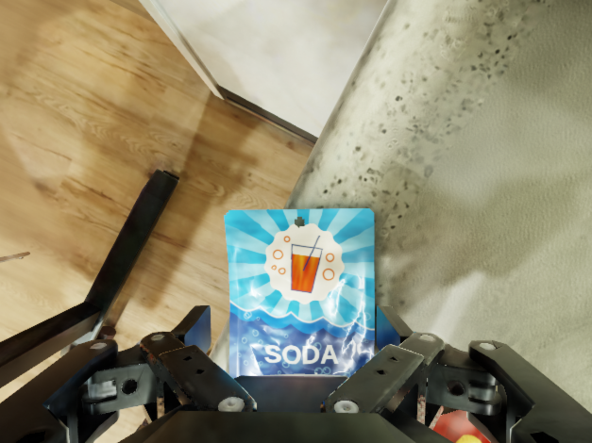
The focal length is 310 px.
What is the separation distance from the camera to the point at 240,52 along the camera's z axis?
571 millimetres

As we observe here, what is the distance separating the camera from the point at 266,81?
25.92 inches

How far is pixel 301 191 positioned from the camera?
0.566 ft

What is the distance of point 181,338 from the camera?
12.1 cm

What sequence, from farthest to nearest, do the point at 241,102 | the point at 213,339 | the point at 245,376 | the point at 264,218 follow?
the point at 213,339, the point at 241,102, the point at 264,218, the point at 245,376

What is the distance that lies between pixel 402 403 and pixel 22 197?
4.452 feet

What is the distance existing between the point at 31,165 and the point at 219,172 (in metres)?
0.632

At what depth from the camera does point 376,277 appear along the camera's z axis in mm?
172

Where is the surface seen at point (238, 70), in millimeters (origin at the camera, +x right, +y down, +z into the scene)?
(-127, -335, 682)

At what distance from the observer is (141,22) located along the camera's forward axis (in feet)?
3.304

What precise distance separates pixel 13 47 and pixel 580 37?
1.455m

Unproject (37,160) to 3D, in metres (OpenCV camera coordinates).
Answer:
(-0.867, -0.204, 1.037)

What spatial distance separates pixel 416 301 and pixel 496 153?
0.300ft

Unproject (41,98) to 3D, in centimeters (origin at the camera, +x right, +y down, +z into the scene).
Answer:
(-84.5, -40.9, 102.5)

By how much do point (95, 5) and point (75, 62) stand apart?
0.197m

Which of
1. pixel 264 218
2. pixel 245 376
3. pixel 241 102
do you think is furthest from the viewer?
pixel 241 102

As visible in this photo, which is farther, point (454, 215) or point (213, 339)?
point (213, 339)

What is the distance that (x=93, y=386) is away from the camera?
0.343 feet

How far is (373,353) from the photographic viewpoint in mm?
169

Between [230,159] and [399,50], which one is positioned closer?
[399,50]

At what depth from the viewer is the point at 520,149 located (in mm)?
167

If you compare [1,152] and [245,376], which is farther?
[1,152]

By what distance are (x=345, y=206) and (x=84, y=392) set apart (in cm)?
13.7
